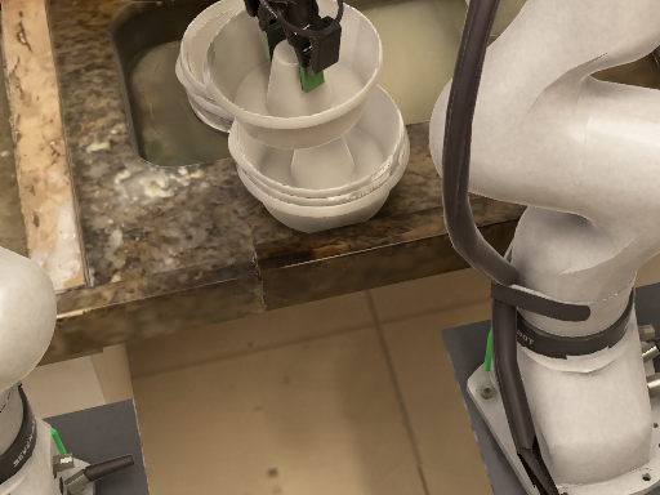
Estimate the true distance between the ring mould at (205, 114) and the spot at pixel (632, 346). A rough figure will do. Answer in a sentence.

distance from the ring mould at (205, 114) to the spot at pixel (632, 346) is roughly 0.7 meters

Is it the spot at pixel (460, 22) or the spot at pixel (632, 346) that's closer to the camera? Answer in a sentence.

Measured from the camera, the closer of the spot at pixel (460, 22) and the spot at pixel (632, 346) is the spot at pixel (632, 346).

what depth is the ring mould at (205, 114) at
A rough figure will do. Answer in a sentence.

The ring mould at (205, 114) appears at a camera distance of 1.8 meters.

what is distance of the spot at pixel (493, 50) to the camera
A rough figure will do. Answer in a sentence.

From where the picture was taken, the spot at pixel (493, 50) is about 1.1 meters away.

